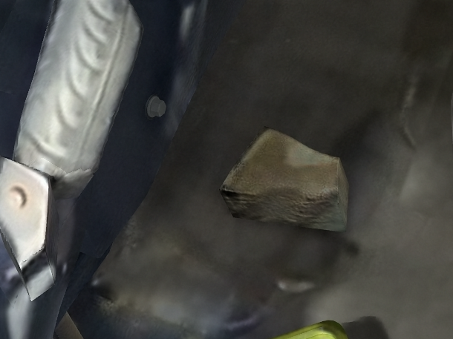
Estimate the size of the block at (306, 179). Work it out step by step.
Actual span ≈ 13.7 cm
Opposite edges: (231, 169), (348, 185)
Span in the image = √((348 - 231)² + (185 - 169)²) = 118 px
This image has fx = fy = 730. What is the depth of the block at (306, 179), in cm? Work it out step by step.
Depth = focal length × actual span / span in the image = 730 × 13.7 / 118 = 84.8 cm
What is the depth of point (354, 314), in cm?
79.2
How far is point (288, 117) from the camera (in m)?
0.929
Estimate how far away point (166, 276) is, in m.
0.875
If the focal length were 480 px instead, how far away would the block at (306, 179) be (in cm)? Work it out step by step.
Depth = focal length × actual span / span in the image = 480 × 13.7 / 118 = 55.7 cm
